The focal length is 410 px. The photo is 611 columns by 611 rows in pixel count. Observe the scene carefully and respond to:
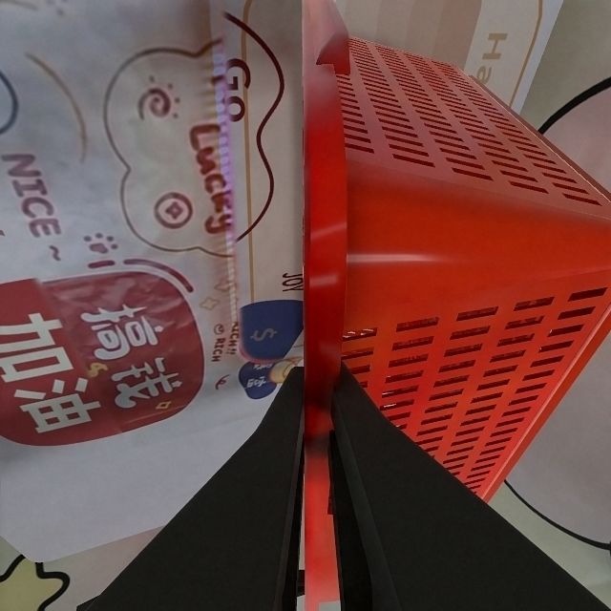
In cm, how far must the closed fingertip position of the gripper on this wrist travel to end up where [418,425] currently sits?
5.5

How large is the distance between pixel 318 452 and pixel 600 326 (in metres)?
0.102

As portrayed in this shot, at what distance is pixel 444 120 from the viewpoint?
0.482 feet

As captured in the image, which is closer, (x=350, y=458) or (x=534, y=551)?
(x=534, y=551)

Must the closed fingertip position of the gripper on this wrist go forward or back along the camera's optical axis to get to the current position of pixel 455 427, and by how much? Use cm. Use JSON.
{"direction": "forward", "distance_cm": 4.2}

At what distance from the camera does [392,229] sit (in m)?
0.091

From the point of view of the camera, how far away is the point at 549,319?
4.72 inches

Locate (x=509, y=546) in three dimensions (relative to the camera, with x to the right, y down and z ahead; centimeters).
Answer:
(2.1, 2.5, 4.4)

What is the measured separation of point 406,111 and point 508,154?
0.037 m

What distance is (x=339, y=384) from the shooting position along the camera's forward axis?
0.284 ft

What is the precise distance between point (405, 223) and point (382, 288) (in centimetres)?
1.5

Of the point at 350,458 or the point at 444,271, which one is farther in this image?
the point at 444,271

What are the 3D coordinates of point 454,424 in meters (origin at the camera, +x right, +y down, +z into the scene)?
(0.054, 0.043, 0.150)

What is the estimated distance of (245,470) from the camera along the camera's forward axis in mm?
62

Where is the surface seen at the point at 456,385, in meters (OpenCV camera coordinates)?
(0.048, 0.025, 0.132)

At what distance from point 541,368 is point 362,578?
0.095 m

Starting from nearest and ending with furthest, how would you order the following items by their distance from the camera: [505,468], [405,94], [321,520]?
1. [321,520]
2. [405,94]
3. [505,468]

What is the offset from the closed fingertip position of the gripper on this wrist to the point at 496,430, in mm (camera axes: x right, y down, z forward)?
(72, 29, 52)

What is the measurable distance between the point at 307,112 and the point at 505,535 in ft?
0.236

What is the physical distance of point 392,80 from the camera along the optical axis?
0.176 meters

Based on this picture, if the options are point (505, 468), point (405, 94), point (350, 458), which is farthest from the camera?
point (505, 468)

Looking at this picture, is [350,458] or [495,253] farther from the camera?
[495,253]

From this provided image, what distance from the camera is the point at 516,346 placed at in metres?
0.125

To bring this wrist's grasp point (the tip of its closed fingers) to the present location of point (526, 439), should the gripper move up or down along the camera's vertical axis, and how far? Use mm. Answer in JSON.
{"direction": "down", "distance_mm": 40}

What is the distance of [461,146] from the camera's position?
0.130 m

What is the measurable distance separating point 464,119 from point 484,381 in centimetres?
9.6

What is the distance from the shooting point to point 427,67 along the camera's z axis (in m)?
0.220
